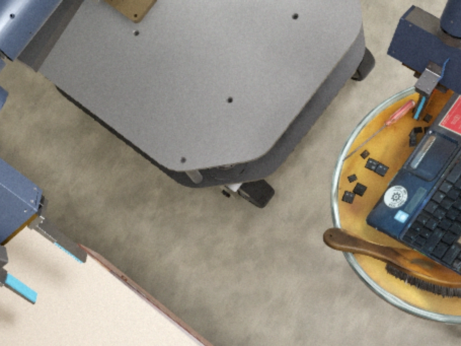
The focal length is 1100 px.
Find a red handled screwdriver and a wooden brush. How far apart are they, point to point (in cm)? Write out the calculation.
Red handled screwdriver: at (403, 109), depth ≈ 176.6 cm
Wooden brush: at (423, 274), depth ≈ 166.7 cm
Difference across the image ≈ 26.1 cm
Depth difference = 176.6 - 166.7 = 9.9 cm
Distance = sqrt(difference across the image^2 + depth difference^2) = sqrt(26.1^2 + 9.9^2) = 27.9 cm
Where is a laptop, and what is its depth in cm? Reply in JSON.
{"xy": [440, 194], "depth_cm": 167.6}
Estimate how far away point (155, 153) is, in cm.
201.8
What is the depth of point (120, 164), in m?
2.466
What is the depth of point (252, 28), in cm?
202.5
